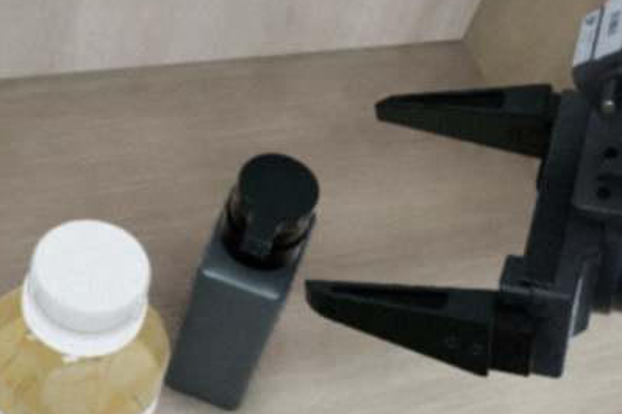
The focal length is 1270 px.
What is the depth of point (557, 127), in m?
0.496
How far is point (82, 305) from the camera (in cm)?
40.7
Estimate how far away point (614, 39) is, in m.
0.410
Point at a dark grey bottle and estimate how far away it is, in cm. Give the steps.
Location: (203, 356)
Endpoints: (190, 282), (281, 315)
Span in pixels = sqrt((281 - 190)**2 + (315 - 282)**2) = 97 px
Real span ~ 4.1 cm
Distance from the camera = focal length * real span / span in pixels = 1270 * 4.1 / 97 = 53.7 cm
